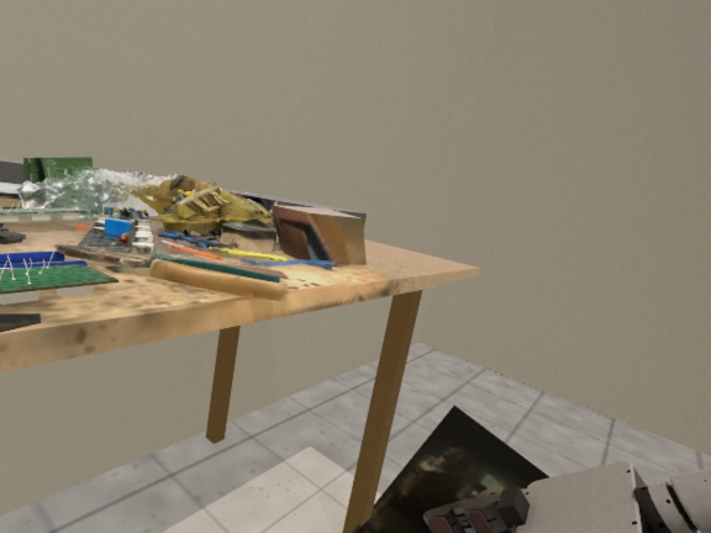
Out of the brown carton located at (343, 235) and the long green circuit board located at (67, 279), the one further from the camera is the brown carton.
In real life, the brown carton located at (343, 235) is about 0.122 meters long.
